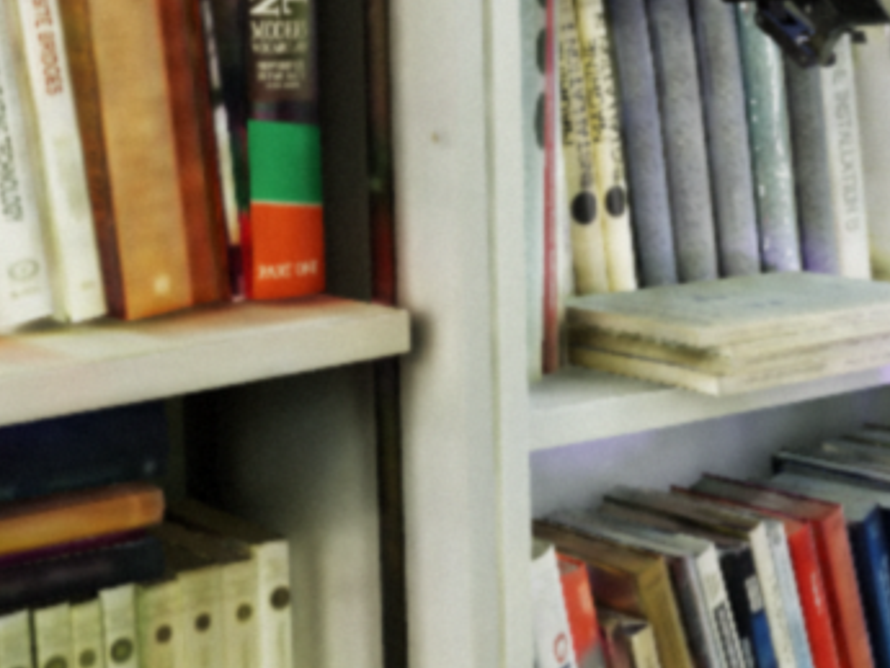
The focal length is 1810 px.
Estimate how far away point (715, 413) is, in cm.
116.2
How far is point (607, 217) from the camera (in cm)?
127.9
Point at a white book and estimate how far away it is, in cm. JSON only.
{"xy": [3, 171], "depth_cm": 100.2}
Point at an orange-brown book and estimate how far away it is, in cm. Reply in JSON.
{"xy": [145, 205], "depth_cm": 102.1}
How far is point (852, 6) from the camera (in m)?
1.119
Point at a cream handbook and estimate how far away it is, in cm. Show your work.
Pixel: (50, 70)
Edges: (16, 74), (69, 66)
Apparent span = √((69 − 16)² + (74 − 66)²) = 54 px
Physical span ≈ 2.9 cm
Distance from the camera = focal length × physical span ÷ apparent span = 1810 × 2.9 ÷ 54 = 97.2 cm
